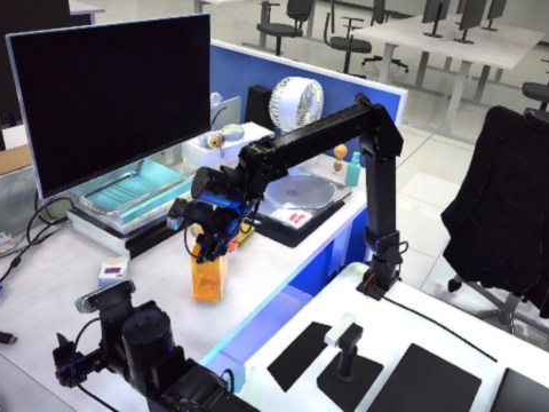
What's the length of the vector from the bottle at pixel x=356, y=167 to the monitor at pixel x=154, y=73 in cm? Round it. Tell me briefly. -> ~69 cm
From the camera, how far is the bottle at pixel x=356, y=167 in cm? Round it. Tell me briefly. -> I'd estimate 150 cm.
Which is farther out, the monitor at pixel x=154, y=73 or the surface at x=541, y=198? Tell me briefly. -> The surface at x=541, y=198 is deeper.
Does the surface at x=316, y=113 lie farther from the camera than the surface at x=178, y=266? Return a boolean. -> true
